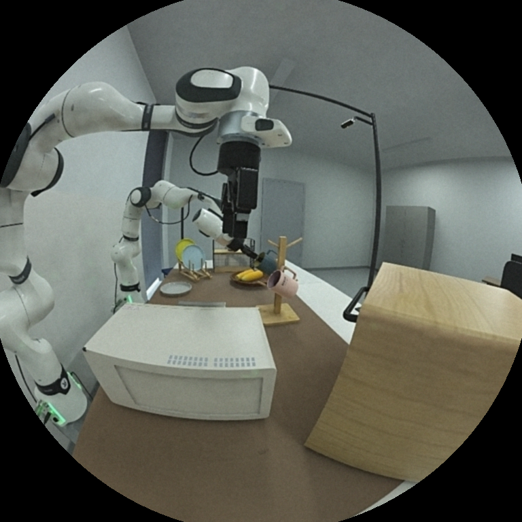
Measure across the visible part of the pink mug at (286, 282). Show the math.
Actual size ~ 11.5 cm
Opposite edges: (272, 274), (297, 289)
Size in the image = sqrt((297 - 272)**2 + (289 - 274)**2) = 29 px
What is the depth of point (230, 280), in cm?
122.0
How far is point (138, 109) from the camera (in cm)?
24.2
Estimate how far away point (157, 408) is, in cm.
26.0
